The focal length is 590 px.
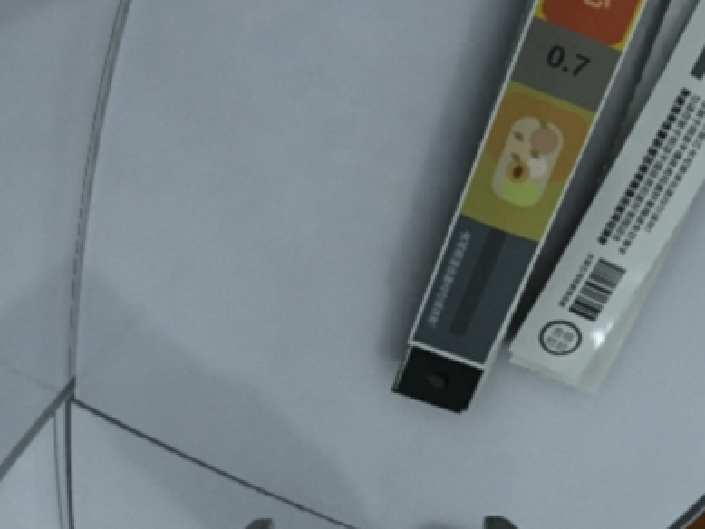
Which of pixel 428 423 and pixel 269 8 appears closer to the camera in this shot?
pixel 269 8

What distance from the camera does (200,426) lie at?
0.245m

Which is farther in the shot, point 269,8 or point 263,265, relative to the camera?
point 263,265

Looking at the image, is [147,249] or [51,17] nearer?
[51,17]

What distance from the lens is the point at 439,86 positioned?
163 mm

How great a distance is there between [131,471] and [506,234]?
222 mm

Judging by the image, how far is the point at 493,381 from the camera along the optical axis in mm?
202

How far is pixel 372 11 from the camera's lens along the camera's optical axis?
158mm

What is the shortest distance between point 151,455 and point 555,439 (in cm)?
18.5

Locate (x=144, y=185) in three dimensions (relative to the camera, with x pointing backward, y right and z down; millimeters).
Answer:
(-199, -73, -29)

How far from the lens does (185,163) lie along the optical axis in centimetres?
19.2

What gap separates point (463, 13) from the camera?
15.3cm

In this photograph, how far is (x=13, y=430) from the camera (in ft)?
0.690

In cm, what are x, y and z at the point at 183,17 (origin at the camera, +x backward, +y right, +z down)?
(-17.0, -5.3, -7.7)

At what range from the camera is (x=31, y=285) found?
19.4 cm

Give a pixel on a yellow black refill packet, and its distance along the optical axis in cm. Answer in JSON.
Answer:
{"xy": [481, 240], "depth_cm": 16.4}

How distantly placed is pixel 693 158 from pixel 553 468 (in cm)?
13.2

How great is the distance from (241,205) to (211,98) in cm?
3.7
